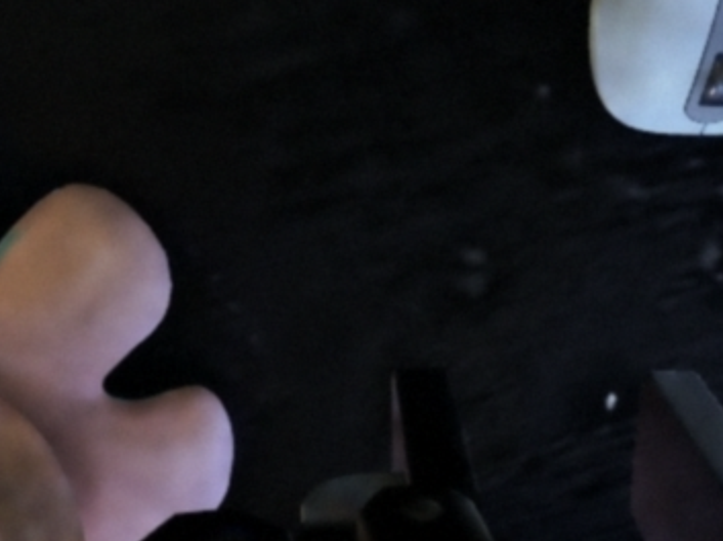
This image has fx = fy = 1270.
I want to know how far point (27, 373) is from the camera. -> Approx. 28.8 cm
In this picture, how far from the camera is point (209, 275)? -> Approx. 31.9 cm
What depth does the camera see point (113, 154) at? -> Approx. 30.1 cm
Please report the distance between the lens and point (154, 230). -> Approx. 31.2 cm
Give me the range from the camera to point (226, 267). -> Approx. 31.8 cm
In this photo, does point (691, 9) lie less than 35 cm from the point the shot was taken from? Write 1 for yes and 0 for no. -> 1
